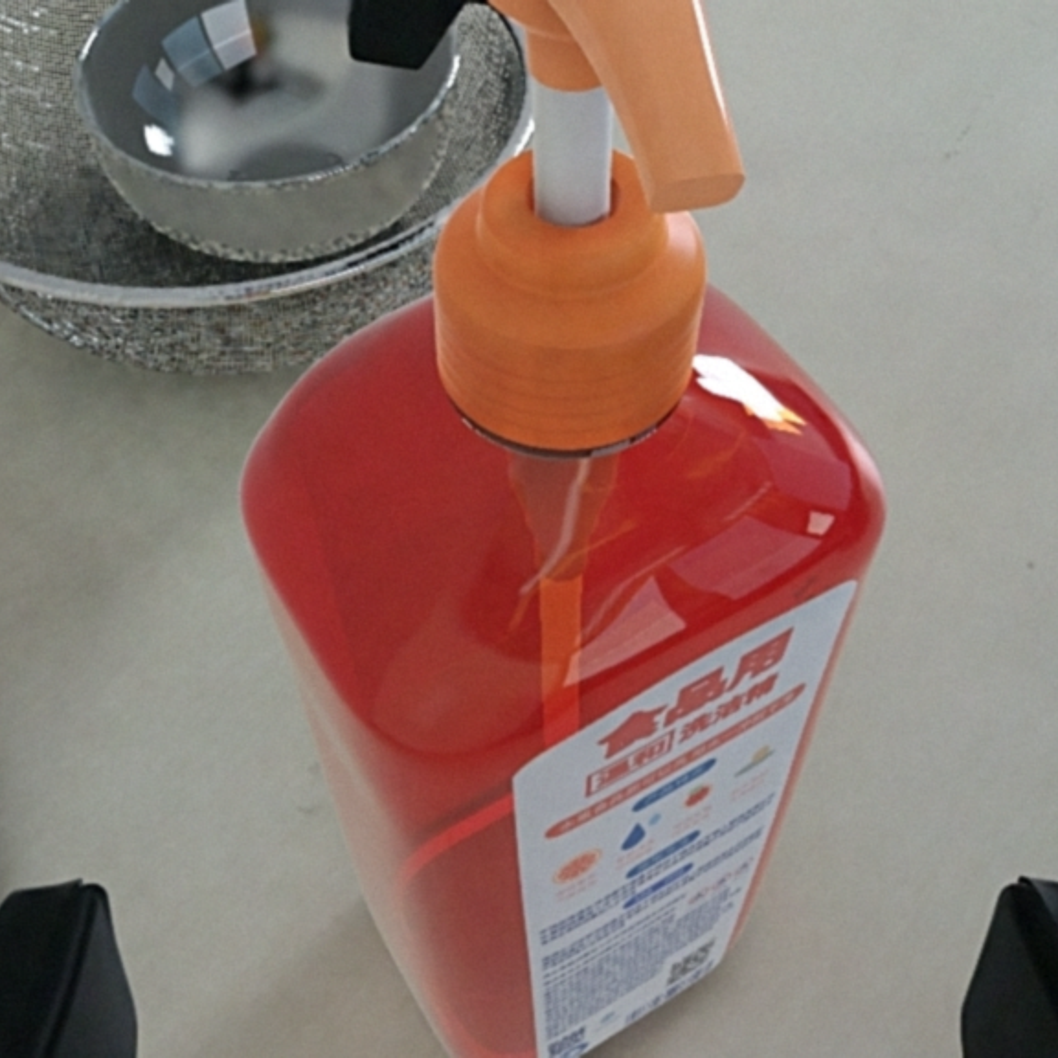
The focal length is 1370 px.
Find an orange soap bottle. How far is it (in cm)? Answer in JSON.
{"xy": [452, 551], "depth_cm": 18.5}
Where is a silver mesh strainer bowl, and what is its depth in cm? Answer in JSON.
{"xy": [11, 287], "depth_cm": 40.9}
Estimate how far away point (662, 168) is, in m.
0.11
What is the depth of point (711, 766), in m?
0.23
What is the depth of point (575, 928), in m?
0.26
